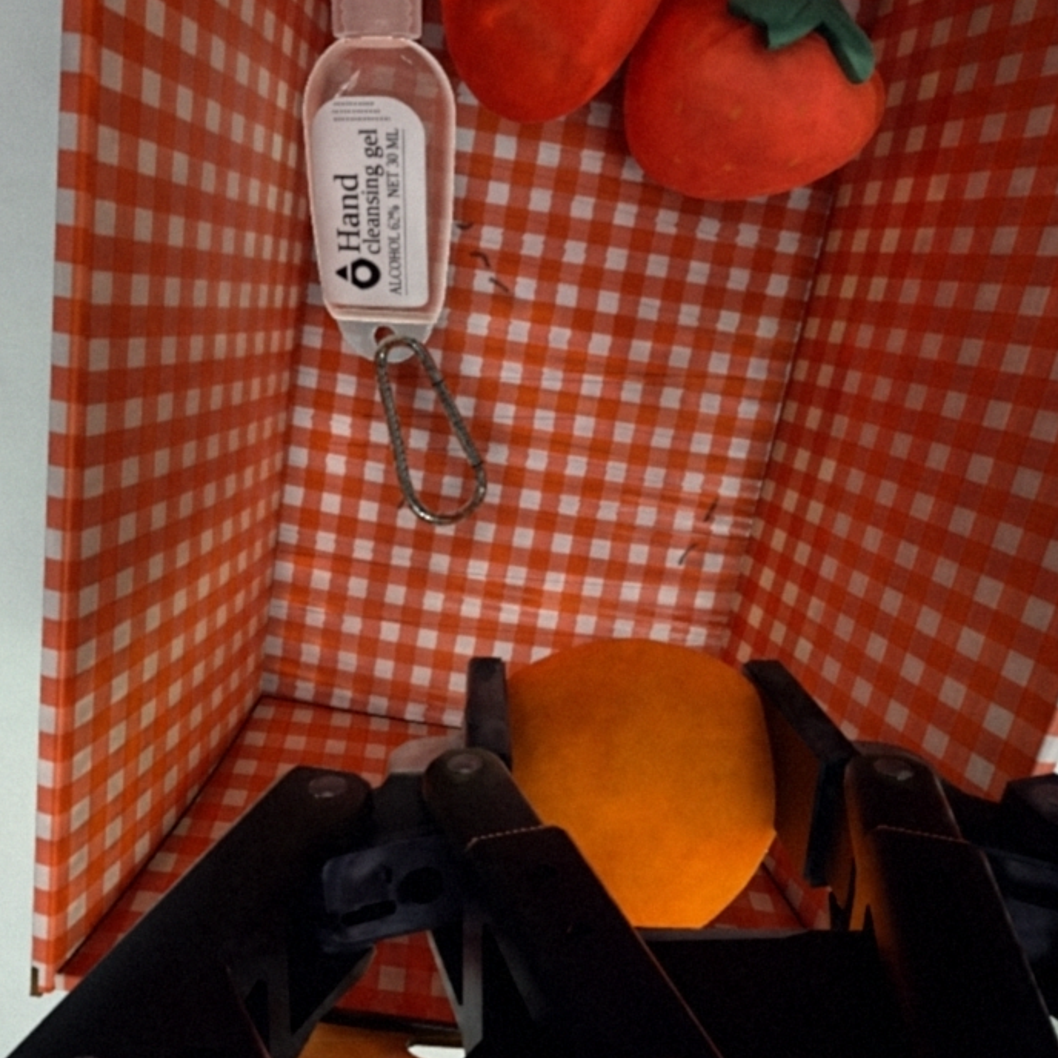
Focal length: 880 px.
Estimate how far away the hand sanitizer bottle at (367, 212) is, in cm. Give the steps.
True size ≈ 3.2 cm
Edge pixels: (312, 217), (451, 205)
Size in the image = √((451 - 312)² + (217 - 205)²) = 140 px
Depth = focal length × true size / size in the image = 880 × 3.2 / 140 = 20.1 cm
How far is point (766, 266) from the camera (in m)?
0.222
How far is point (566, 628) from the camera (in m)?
0.240
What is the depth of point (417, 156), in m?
0.192
